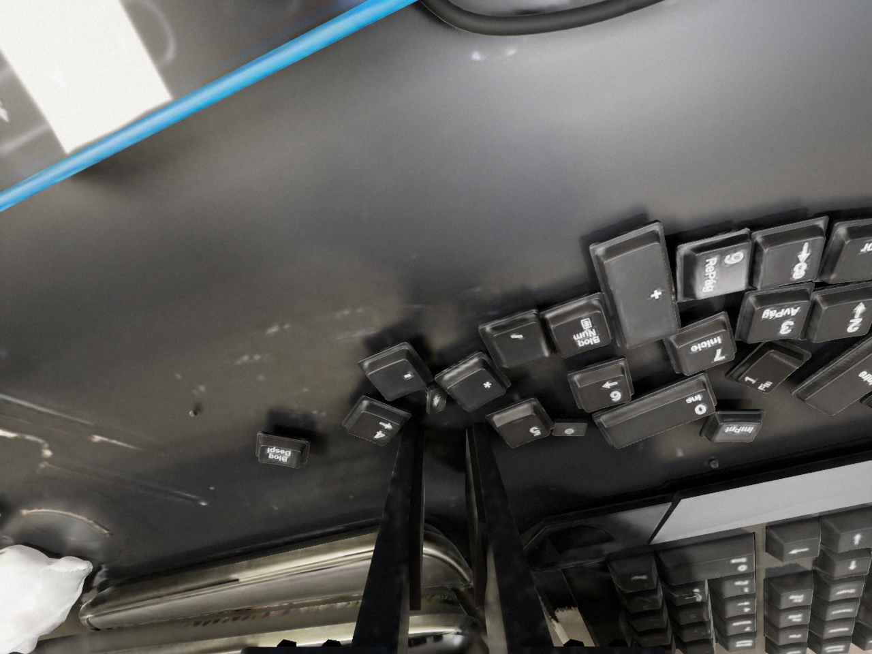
### What's the offset between my fingertips and pixel <37, 532>, per axis of my own frame? Reply in plain English.
The displacement from the fingertips to pixel <37, 532> in the end-effector frame is 7.0 inches left, 2.0 inches down and 1.0 inches forward.

### Is pixel <556, 465> leftward or rightward of the gripper? Reply in plain English.
Horizontally, pixel <556, 465> is offset from the gripper to the right.

### Please check if the fingers are aligned to pixel <427, 531> within 0.7 inches.
No.

### what depth is pixel <556, 465> at
Reply in plain English.
From the lens, pixel <556, 465> is about 7.3 inches away.

### How far in front of the tool tip does pixel <427, 531> sit along the gripper's pointing direction, ignoring sideways offset? Reply in plain English.
Depth-wise, along the approach, pixel <427, 531> lies in front of the fingers by 0.3 inches.

